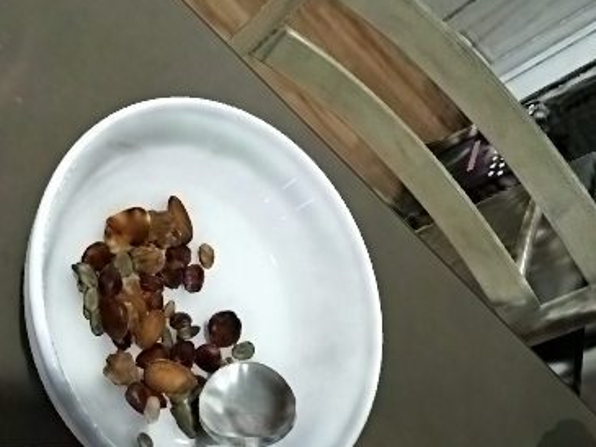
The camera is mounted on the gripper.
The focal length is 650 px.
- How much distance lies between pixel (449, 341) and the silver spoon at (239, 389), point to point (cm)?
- 20.3 centimetres
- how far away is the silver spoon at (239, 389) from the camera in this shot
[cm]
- 28.7 centimetres
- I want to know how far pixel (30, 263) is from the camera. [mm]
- 209 millimetres
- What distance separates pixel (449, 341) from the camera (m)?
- 0.448 metres
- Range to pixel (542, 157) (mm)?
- 641 millimetres
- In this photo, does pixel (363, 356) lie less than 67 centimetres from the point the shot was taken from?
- Yes
